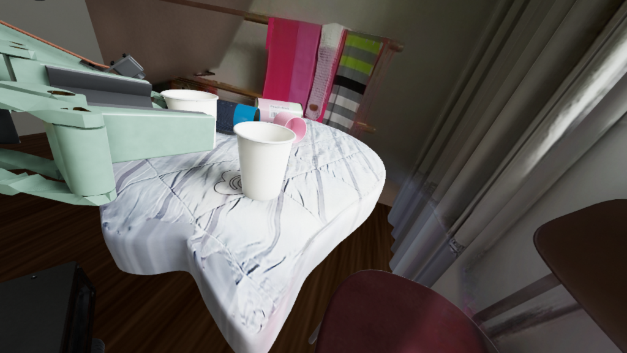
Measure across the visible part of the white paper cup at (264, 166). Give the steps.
Real size ~ 10.4 cm
Edges: (264, 122), (264, 200)
Apparent size = 200 - 122 = 78 px
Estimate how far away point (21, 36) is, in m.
0.177
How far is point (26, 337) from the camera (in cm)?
34.4
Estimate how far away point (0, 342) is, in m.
0.334
